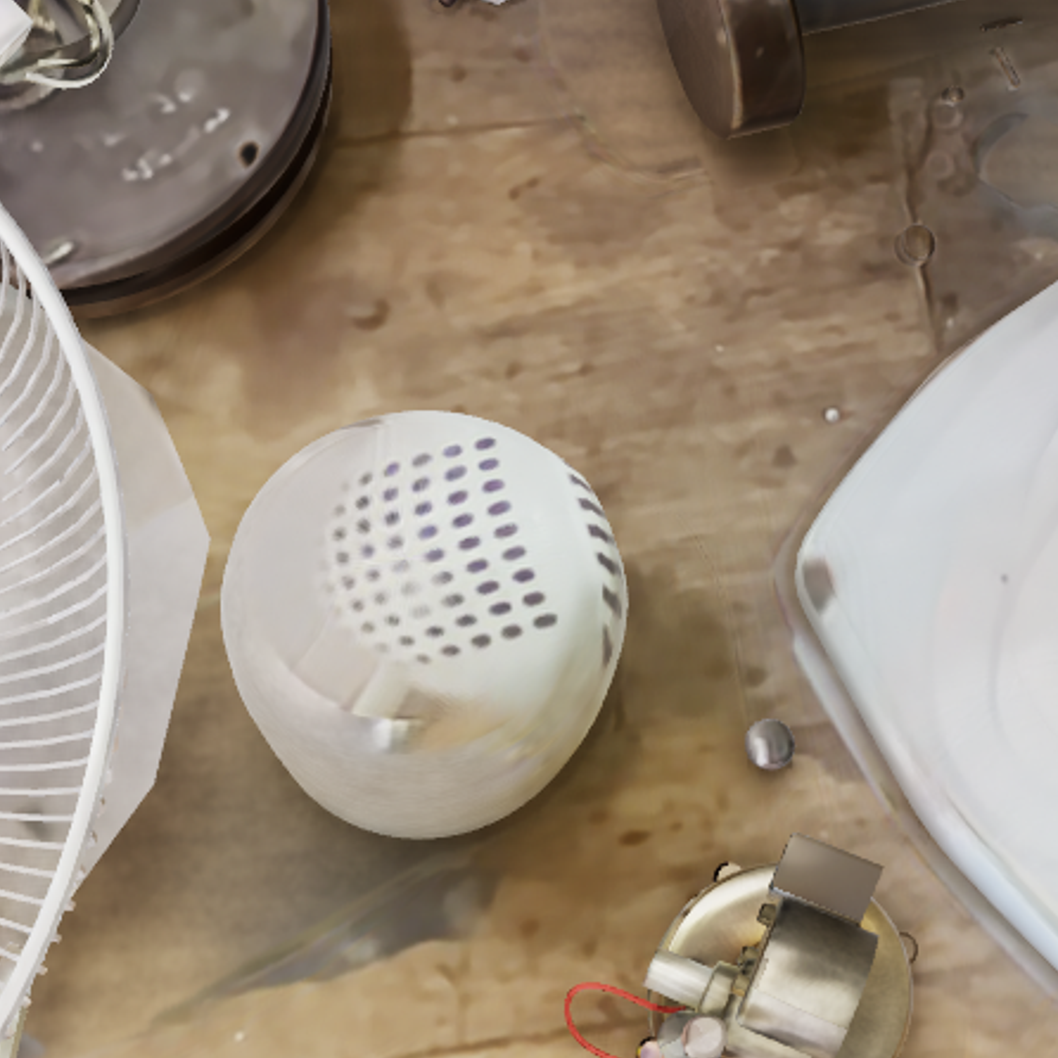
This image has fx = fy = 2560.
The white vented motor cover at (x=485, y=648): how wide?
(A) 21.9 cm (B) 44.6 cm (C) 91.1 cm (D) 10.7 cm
(D)
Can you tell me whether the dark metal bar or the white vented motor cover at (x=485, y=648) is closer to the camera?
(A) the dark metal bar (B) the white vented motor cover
(B)
